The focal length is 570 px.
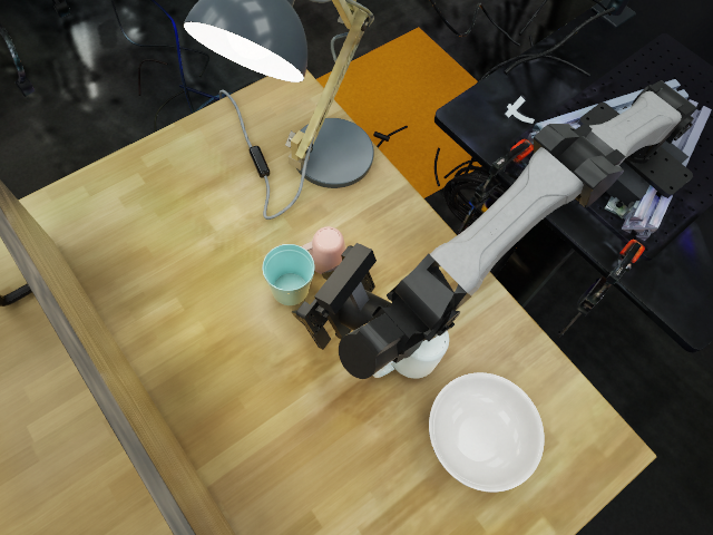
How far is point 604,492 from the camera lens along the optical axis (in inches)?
31.48

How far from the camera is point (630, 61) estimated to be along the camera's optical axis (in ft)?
3.75

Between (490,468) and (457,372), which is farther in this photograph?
(457,372)

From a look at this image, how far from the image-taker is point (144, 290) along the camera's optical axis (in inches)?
34.49

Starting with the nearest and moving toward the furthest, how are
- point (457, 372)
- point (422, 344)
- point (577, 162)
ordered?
point (577, 162), point (422, 344), point (457, 372)

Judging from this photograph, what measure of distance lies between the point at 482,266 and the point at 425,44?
1.69m

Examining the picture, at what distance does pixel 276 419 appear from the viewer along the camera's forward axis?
80.8 centimetres

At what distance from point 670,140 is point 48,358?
1.00m

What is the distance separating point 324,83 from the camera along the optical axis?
2018 millimetres

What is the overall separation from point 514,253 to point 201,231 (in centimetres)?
70.0

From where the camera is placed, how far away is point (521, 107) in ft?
3.56

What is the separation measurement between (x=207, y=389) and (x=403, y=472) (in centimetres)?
30.0

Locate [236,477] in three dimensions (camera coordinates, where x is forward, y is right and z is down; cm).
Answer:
(77.1, -16.2, 28.4)

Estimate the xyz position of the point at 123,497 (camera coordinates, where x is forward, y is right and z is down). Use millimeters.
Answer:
(749, -308, 304)

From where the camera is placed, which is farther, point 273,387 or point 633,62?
point 633,62

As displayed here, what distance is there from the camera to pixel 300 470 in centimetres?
78.1

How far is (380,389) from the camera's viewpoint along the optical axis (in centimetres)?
83.8
